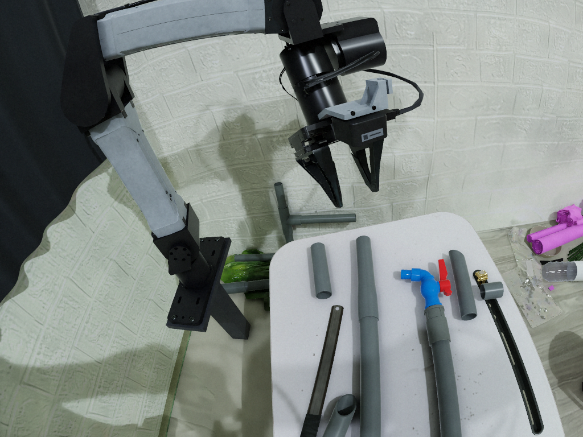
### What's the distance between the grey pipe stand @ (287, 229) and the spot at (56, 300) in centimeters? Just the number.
56.8

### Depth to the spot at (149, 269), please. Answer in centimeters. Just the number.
62.1

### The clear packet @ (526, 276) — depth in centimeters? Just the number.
57.9

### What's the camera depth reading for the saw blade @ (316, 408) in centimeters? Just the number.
32.0

